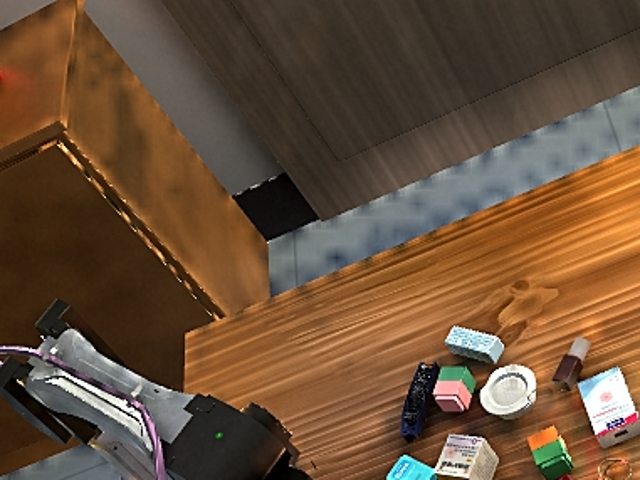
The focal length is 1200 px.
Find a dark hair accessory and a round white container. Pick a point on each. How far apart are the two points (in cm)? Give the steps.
Dark hair accessory: at (419, 412), depth ≈ 138.0 cm
Round white container: at (498, 395), depth ≈ 133.9 cm
Gap across the image ≈ 8.9 cm
Depth gap = 138.0 − 133.9 = 4.1 cm
Total distance = √(gap across the image² + depth gap²) = √(8.9² + 4.1²) = 9.8 cm
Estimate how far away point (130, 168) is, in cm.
236.6
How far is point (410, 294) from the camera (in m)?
1.52
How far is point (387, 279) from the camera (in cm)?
156.0
